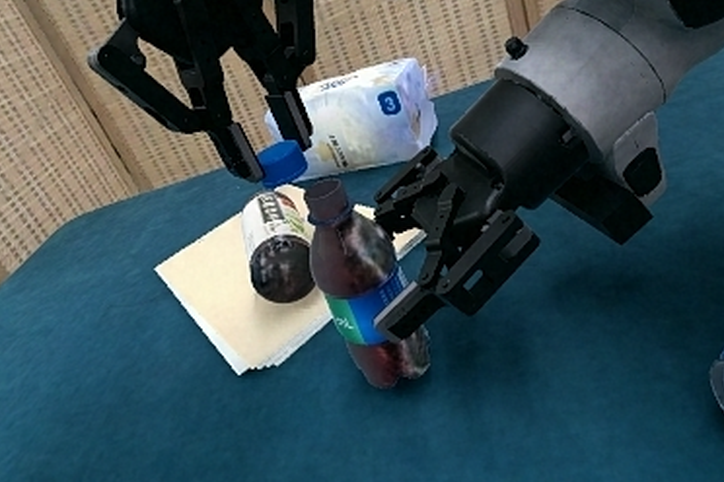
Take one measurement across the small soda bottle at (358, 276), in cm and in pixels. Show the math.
Actual size ≈ 14.6 cm
Opposite edges: (322, 181), (398, 378)
Size in the image = sqrt((398 - 322)^2 + (378 - 181)^2) = 211 px
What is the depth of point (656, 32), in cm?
27.4
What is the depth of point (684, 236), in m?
0.392
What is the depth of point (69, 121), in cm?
117.9
